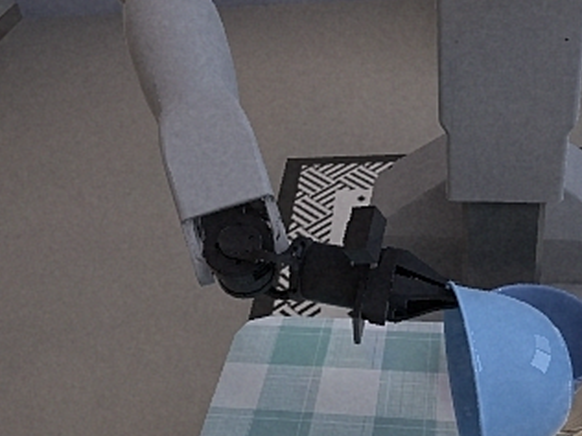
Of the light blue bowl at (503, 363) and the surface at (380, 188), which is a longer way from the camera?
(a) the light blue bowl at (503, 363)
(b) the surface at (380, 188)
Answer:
b
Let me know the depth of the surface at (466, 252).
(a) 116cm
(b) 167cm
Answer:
a
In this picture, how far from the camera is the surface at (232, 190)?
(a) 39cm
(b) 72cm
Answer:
b
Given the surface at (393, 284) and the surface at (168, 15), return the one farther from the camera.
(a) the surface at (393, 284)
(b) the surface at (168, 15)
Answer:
b
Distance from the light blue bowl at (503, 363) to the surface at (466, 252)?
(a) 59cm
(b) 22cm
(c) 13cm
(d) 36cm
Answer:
a
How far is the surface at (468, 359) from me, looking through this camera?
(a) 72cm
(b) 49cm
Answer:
a
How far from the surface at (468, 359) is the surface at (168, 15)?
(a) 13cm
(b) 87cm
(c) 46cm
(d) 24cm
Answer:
c
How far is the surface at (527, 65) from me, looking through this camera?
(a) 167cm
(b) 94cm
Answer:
b
